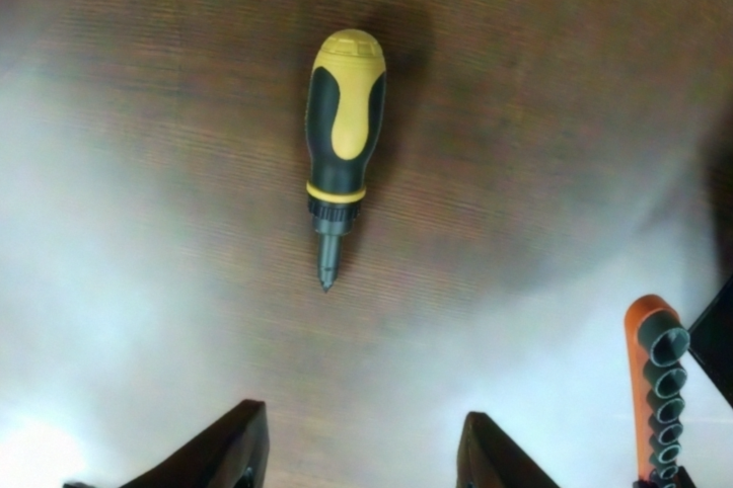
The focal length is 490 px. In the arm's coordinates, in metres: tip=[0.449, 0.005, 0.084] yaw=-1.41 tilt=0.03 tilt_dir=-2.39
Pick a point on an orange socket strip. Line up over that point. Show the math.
Orange socket strip: pixel (642, 431)
Where the gripper would land: (371, 204)
Error right in the picture: about 0.110 m
Error up in the picture: about -0.054 m
Picture right, in the arm's axes = (cos(yaw), sin(yaw)) = (cos(-1.41), sin(-1.41)) = (0.160, -0.987)
Picture up, in the arm's axes = (-sin(yaw), cos(yaw)) = (0.987, 0.160)
Move = error right * picture right + error up * picture up = 0.110 * (0.160, -0.987) + (-0.054) * (0.987, 0.160) = (-0.036, -0.117) m
New position = tip + move = (0.449, 0.005) + (-0.036, -0.117) = (0.413, -0.112) m
Distance to move = sqrt((-0.036)^2 + (-0.117)^2) = 0.122 m
Already lined up (within 0.02 m)? 0.122 >= 0.02, so no
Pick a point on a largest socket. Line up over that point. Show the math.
Largest socket: pixel (667, 335)
Where the gripper would land: (371, 204)
Error right in the picture: about 0.102 m
Error up in the picture: about -0.007 m
Picture right, in the arm's axes = (cos(yaw), sin(yaw)) = (cos(-1.41), sin(-1.41)) = (0.160, -0.987)
Picture up, in the arm's axes = (-sin(yaw), cos(yaw)) = (0.987, 0.160)
Move = error right * picture right + error up * picture up = 0.102 * (0.160, -0.987) + (-0.007) * (0.987, 0.160) = (0.009, -0.102) m
New position = tip + move = (0.449, 0.005) + (0.009, -0.102) = (0.458, -0.097) m
Distance to move = sqrt(0.009^2 + (-0.102)^2) = 0.102 m
Already lined up (within 0.02 m)? 0.102 >= 0.02, so no
